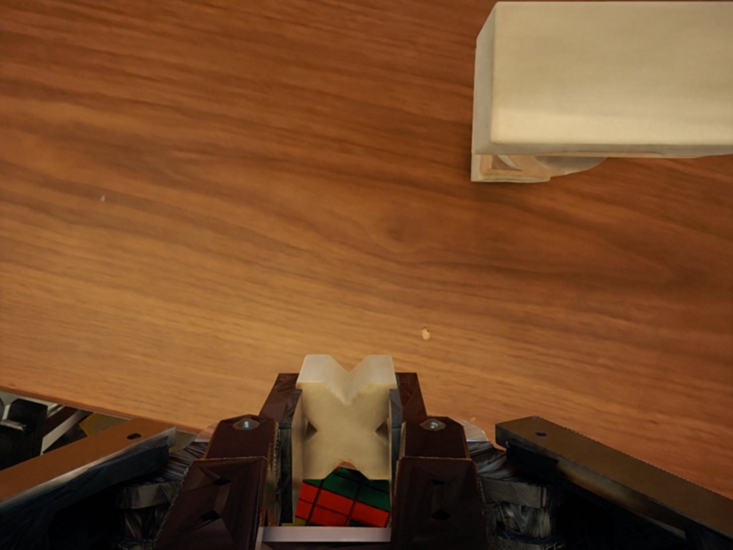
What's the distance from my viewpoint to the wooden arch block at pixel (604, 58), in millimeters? approx. 125 millimeters
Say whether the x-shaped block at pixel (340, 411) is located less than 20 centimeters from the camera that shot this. yes
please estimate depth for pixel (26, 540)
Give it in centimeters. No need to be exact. approx. 9 centimeters
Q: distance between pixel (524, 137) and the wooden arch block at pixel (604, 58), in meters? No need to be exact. approx. 0.02 meters
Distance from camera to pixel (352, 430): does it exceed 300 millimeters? no
